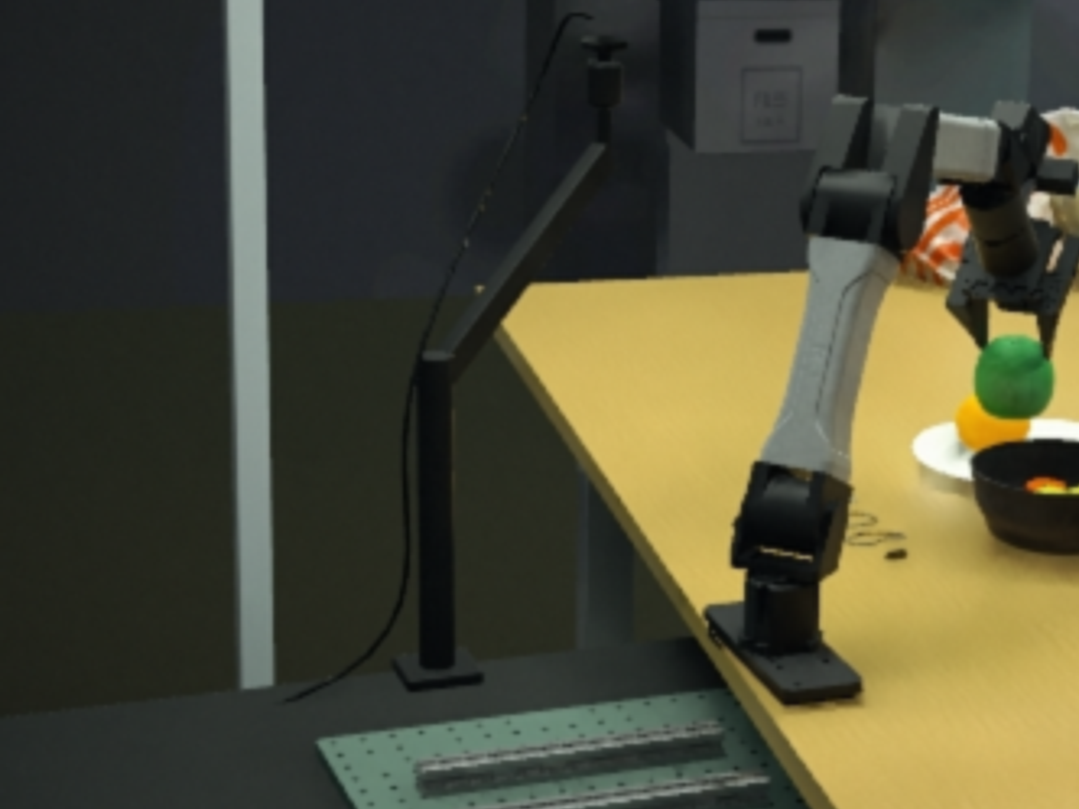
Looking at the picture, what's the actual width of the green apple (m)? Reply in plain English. Maybe 0.08 m.
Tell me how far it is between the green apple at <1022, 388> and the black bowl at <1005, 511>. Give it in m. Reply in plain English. 0.18 m or so.
